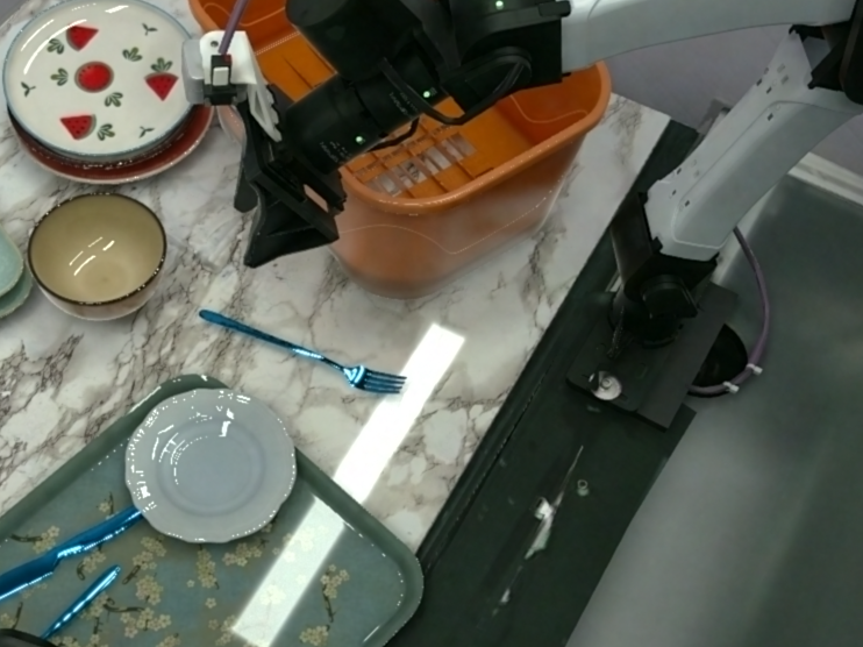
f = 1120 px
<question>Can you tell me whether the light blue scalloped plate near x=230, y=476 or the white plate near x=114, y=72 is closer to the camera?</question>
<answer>the light blue scalloped plate</answer>
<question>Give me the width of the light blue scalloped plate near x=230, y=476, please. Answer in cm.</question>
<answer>14.8 cm or so.</answer>
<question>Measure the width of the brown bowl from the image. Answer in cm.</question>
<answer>My estimate is 13.1 cm.</answer>
